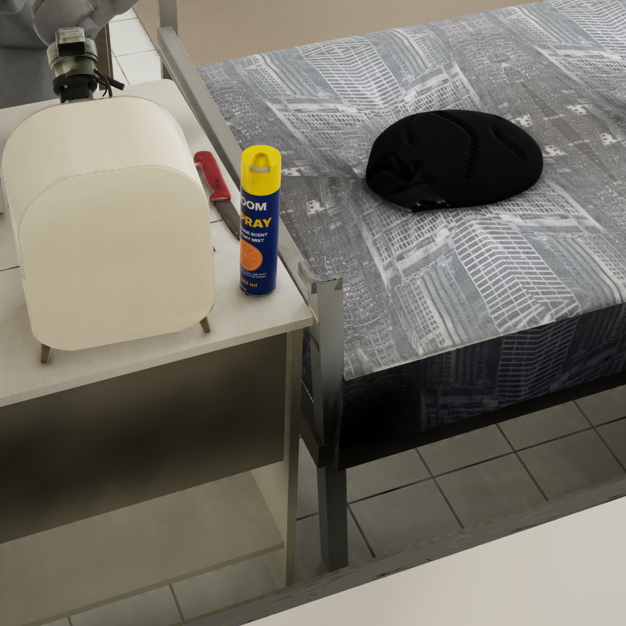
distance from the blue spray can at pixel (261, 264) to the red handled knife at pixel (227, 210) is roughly 0.23 m
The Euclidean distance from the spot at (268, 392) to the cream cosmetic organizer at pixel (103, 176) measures 0.55 m.
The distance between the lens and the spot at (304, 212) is 2.12 m.
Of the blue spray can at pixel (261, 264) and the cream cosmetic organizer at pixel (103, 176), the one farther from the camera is the blue spray can.
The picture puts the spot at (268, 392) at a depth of 1.89 m.
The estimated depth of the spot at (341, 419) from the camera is 1.95 m.
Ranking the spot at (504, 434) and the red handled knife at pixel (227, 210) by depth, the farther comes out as the spot at (504, 434).
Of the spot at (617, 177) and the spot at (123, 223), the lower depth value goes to the spot at (123, 223).
